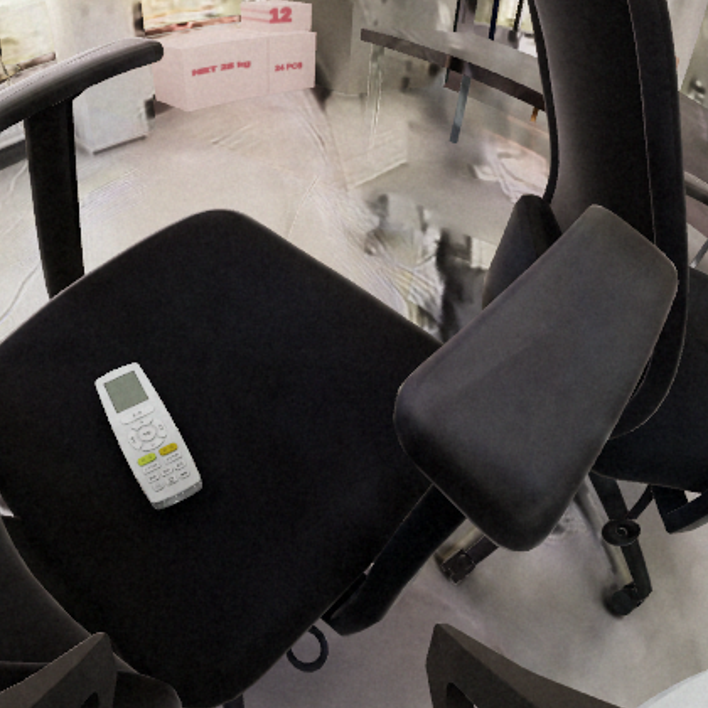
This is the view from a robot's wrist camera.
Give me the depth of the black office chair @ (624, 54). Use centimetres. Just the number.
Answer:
30.5
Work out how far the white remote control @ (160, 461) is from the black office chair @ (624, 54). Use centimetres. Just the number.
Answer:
50.1
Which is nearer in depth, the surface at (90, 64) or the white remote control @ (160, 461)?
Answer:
white remote control @ (160, 461)
